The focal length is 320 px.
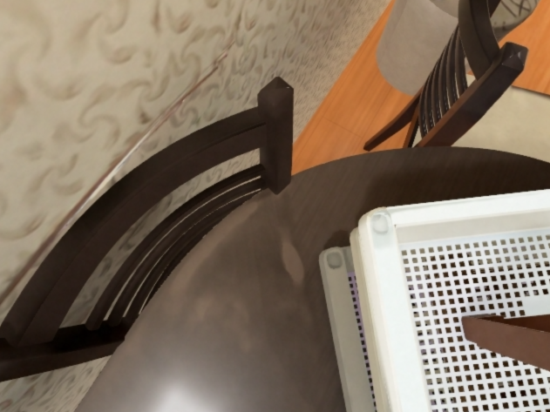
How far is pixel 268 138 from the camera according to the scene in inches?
15.90

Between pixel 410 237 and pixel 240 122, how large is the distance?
24.0 cm

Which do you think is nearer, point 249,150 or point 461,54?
point 249,150

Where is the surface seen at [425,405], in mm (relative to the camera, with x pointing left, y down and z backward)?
(-134, 178, -286)

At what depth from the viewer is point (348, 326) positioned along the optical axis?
405 millimetres

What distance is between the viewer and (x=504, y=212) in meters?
0.32

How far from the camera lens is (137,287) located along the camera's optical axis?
48.4 centimetres

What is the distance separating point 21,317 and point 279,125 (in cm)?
34.3

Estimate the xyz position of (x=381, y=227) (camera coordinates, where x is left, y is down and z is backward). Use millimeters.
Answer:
(-110, 22, -333)

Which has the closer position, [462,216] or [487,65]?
[462,216]

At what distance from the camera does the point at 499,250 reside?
15.02 inches

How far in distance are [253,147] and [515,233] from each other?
0.34 metres

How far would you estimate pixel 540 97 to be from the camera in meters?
0.88

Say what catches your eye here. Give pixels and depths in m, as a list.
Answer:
- chair (26, 350): 0.331 m

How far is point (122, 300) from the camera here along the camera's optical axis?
46.8 cm

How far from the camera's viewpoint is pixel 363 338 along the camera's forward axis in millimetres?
467

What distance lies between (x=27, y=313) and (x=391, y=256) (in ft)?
1.24

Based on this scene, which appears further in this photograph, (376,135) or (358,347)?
(376,135)
